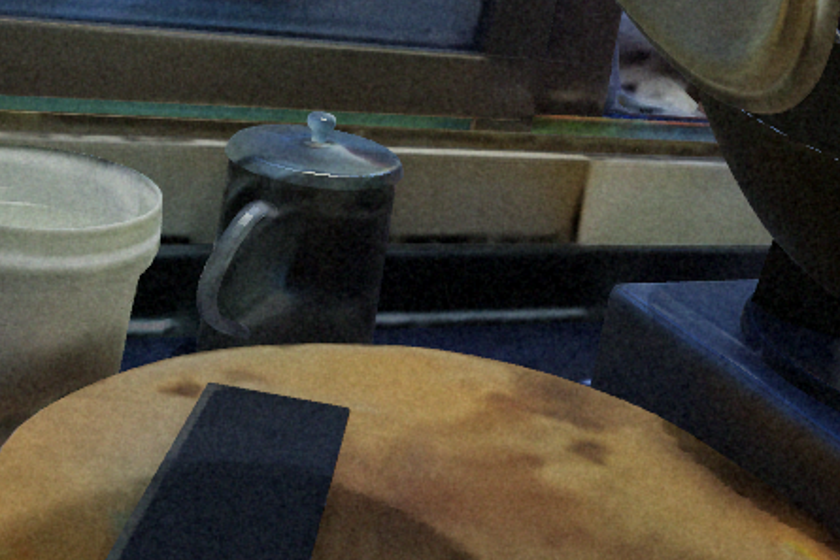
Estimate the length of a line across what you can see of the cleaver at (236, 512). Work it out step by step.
Real span: about 7.1 cm
Endpoints: (145, 489), (317, 534)
Span in pixels = sqrt((317 - 145)^2 + (534 - 489)^2) = 178 px
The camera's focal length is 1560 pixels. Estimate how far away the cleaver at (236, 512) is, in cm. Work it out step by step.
Distance from the camera = focal length * real span / span in pixels = 1560 * 7.1 / 178 = 62.2 cm
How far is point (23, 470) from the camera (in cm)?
61.6
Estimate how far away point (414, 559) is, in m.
0.61
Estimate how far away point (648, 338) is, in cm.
85.6
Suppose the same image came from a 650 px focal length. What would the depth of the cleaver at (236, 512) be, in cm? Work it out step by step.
Distance from the camera = focal length * real span / span in pixels = 650 * 7.1 / 178 = 25.9 cm
